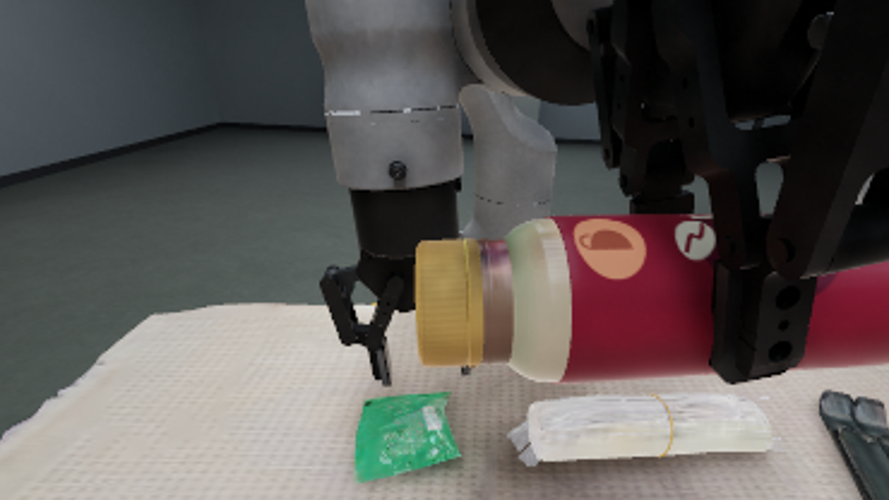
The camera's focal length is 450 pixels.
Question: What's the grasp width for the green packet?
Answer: 3.2 in

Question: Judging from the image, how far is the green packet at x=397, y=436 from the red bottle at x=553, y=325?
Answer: 12.4 in

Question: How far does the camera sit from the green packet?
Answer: 15.3 in

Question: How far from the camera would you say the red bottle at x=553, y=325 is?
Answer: 4.7 in

